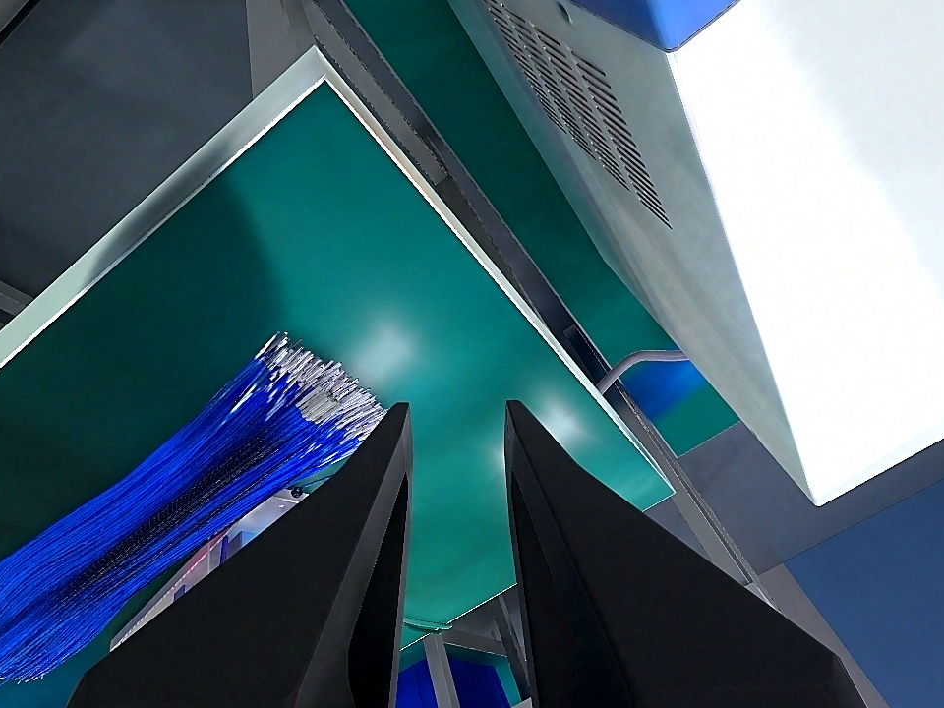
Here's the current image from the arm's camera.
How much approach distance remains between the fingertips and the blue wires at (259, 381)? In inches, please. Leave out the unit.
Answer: 5.3
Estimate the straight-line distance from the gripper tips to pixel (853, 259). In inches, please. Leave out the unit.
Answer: 7.9
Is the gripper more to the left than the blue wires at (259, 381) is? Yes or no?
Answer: no
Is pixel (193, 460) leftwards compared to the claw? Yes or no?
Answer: yes
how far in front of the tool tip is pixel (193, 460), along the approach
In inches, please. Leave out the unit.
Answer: 5.0
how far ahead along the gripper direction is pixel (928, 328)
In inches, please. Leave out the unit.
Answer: 5.8
